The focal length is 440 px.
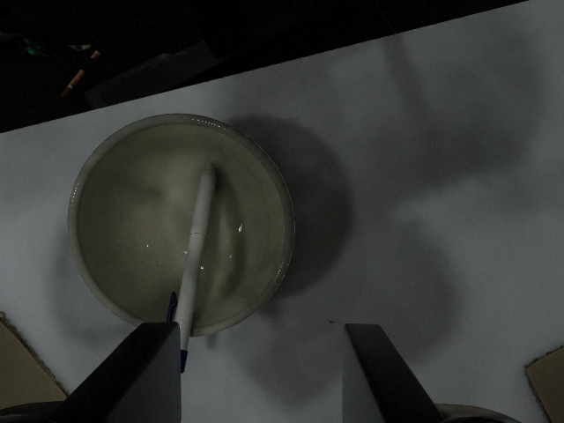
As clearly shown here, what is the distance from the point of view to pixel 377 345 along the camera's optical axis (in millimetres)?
71

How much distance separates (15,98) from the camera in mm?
998

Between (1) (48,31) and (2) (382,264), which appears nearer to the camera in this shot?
(2) (382,264)

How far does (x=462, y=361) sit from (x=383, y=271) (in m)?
0.094

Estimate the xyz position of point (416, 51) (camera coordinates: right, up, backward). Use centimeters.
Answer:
(9.2, 11.0, -30.2)

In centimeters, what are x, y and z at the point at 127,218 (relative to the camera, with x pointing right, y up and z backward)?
(-10.5, -0.5, -29.7)

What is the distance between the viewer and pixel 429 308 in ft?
1.074

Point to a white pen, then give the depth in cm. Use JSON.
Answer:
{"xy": [209, 176], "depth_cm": 28.8}

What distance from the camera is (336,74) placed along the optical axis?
303mm

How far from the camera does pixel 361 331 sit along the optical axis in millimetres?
78

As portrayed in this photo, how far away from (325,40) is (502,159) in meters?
0.765

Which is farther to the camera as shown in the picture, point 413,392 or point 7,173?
point 7,173

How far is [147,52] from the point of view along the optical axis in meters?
0.989

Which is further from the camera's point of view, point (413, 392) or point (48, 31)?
point (48, 31)

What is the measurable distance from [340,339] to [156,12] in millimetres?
903

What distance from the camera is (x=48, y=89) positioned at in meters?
0.997

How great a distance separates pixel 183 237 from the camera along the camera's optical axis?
12.21 inches

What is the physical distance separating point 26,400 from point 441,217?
336mm
